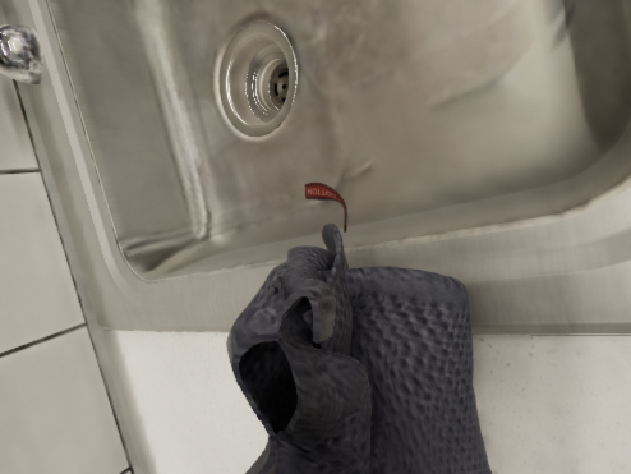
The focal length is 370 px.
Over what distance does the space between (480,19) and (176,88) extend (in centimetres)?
33.3

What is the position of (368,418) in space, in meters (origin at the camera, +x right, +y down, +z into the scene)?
(0.018, 0.066, 0.135)

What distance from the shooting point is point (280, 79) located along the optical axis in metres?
0.44

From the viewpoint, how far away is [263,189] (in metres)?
0.41

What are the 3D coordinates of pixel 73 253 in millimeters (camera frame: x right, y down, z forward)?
(-305, 21, 445)

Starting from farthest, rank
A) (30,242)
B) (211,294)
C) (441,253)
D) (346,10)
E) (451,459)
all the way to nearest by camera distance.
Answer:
(30,242) → (346,10) → (211,294) → (441,253) → (451,459)

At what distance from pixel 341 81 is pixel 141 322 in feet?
1.00

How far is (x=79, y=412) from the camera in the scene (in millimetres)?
434

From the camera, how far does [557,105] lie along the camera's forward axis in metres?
0.25

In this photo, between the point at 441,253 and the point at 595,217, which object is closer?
the point at 595,217

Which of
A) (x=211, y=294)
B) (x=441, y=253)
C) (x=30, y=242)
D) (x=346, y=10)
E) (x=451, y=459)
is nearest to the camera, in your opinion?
(x=451, y=459)

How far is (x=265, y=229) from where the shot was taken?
40.7 centimetres

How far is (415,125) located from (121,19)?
35.9cm

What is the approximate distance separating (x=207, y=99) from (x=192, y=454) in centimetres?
39.2

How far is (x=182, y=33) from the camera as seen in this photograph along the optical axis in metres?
0.43

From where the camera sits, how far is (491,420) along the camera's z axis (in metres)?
0.19

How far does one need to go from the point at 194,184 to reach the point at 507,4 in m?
0.35

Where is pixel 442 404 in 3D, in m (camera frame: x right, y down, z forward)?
(0.051, 0.069, 0.156)

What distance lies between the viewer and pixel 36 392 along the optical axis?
403 mm

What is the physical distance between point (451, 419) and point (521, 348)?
0.05 metres

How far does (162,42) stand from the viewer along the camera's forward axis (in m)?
0.44

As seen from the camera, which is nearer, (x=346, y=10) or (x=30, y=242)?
(x=346, y=10)
